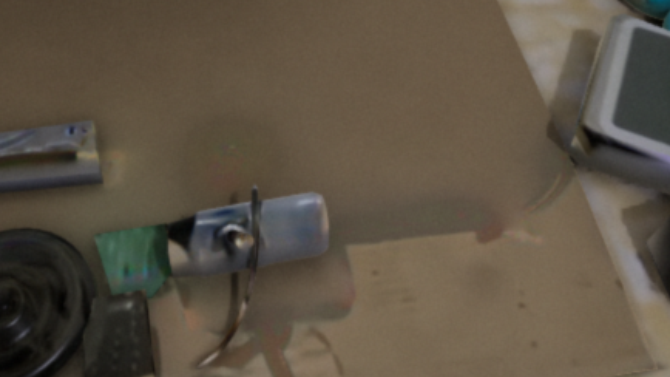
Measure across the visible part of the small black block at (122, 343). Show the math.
Real size: about 4.4 cm
Edge pixels: (83, 348), (152, 340)
Apparent size = sqrt((152 - 83)^2 + (348 - 340)^2) = 69 px
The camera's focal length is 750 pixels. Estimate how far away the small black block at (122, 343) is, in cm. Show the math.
Distance from the camera = focal length * real size / apparent size = 750 * 4.4 / 69 = 47.8 cm
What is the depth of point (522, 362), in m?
0.50
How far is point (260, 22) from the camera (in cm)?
63.4
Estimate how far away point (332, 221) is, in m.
0.54
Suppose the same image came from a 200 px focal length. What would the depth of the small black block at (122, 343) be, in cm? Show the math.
Distance from the camera = focal length * real size / apparent size = 200 * 4.4 / 69 = 12.8 cm
